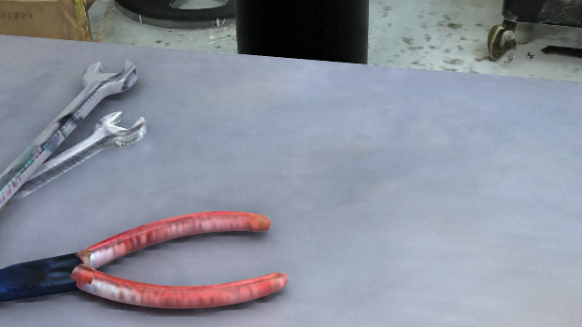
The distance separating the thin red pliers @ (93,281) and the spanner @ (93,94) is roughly 5.5 inches.
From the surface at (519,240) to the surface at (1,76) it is 11.9 inches.
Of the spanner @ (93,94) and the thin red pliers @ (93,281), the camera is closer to the thin red pliers.
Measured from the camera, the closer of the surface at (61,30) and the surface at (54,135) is the surface at (54,135).
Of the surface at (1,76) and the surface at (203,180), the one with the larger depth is the surface at (1,76).
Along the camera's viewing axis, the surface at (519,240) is 15.9 inches out.
